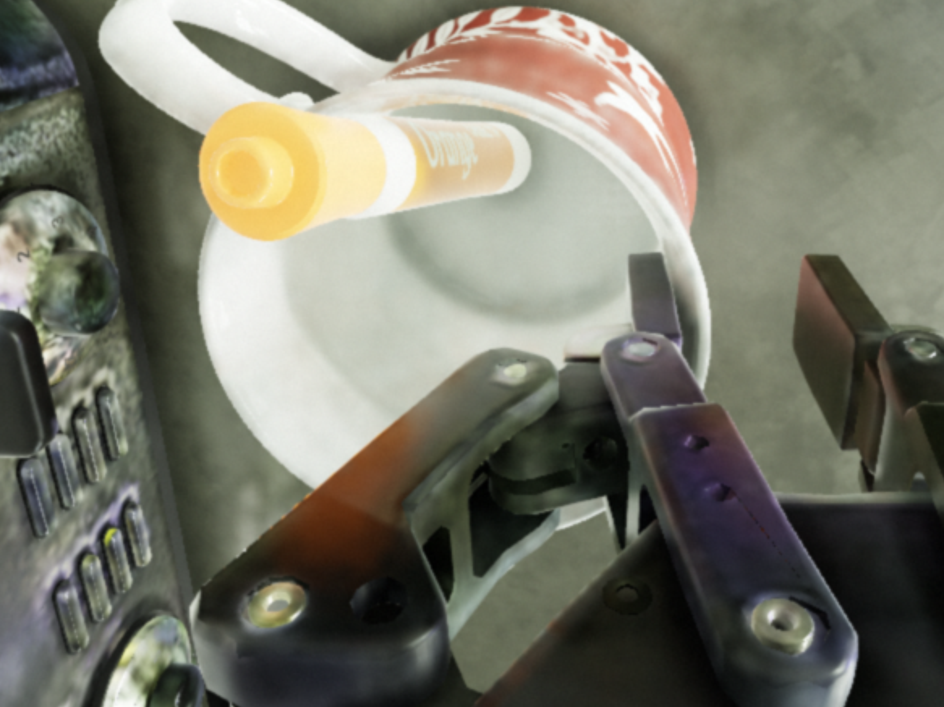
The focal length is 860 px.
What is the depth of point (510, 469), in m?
0.121
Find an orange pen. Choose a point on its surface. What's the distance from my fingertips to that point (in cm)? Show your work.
Where the fingertips would meet: pixel (728, 296), depth ≈ 17.4 cm
Orange pen: pixel (497, 154), depth ≈ 19.4 cm
Ahead = object depth − fingertip depth = 19.4 − 17.4 = 2.0 cm
Right of the fingertips ≈ -4.9 cm
Down from the fingertips ≈ -3.1 cm
Total distance = √(ahead² + right² + down²) = √(2.0² + (-4.9)² + (-3.1)²) = 6.1 cm
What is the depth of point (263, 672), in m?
0.077
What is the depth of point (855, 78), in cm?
22.0
